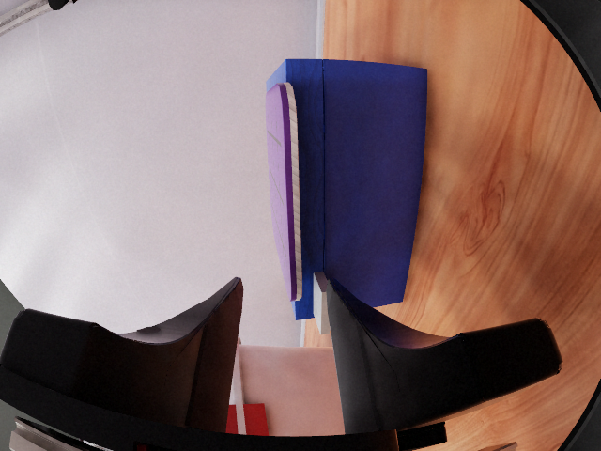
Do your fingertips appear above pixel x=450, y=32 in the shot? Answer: No.
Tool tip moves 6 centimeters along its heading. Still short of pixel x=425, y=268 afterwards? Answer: No.
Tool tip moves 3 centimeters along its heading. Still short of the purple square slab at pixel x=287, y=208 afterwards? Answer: No.
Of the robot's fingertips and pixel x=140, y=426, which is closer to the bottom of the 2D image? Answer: Pixel x=140, y=426.
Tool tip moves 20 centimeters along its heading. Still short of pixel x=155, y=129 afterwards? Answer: Yes.
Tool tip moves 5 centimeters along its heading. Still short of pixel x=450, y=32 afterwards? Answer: Yes.
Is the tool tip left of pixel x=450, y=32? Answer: Yes.
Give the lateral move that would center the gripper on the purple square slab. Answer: 0.3 centimeters right.
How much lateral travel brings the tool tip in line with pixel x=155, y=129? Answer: 22.3 centimeters left.
